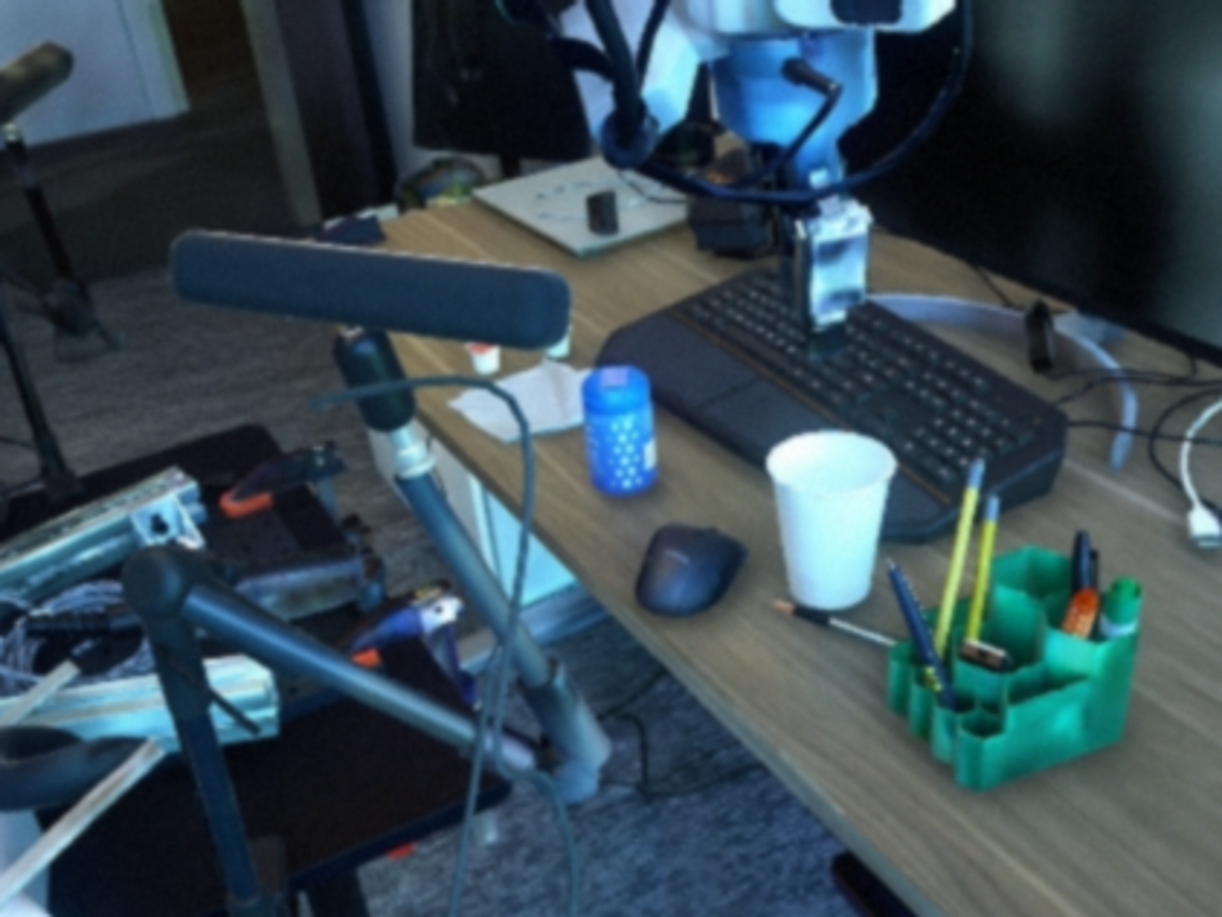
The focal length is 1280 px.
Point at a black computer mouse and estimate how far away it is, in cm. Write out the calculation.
Location: (692, 558)
Edges: (647, 552), (725, 591)
Size in pixels = sqrt((725 - 647)^2 + (591 - 552)^2) = 87 px
True size ≈ 6.5 cm
Depth = focal length * true size / size in pixels = 1280 * 6.5 / 87 = 95.6 cm
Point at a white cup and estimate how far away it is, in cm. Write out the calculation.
Location: (828, 503)
Edges: (831, 433), (831, 608)
Size in pixels = 608 - 433 = 175 px
True size ≈ 12.8 cm
Depth = focal length * true size / size in pixels = 1280 * 12.8 / 175 = 93.6 cm
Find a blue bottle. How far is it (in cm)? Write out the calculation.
Location: (631, 425)
Edges: (613, 365), (624, 496)
Size in pixels = sqrt((624 - 613)^2 + (496 - 365)^2) = 131 px
True size ≈ 10.9 cm
Depth = focal length * true size / size in pixels = 1280 * 10.9 / 131 = 106.5 cm
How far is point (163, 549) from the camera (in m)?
0.582
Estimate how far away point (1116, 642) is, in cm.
74.3
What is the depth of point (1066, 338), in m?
1.218
